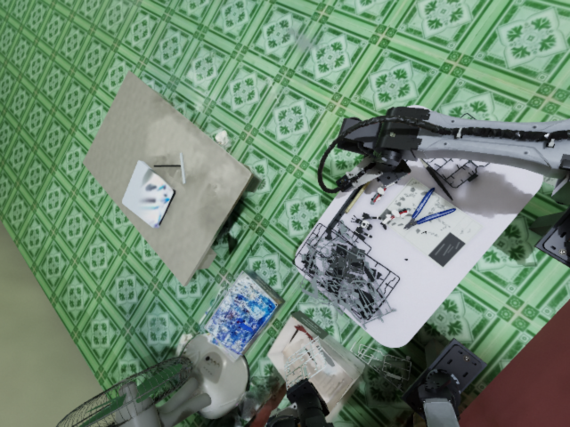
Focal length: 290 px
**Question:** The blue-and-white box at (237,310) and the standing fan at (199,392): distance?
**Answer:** 40.6 cm

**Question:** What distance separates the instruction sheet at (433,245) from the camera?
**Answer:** 76.4 cm

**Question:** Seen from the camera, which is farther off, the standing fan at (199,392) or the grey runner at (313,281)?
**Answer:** the standing fan

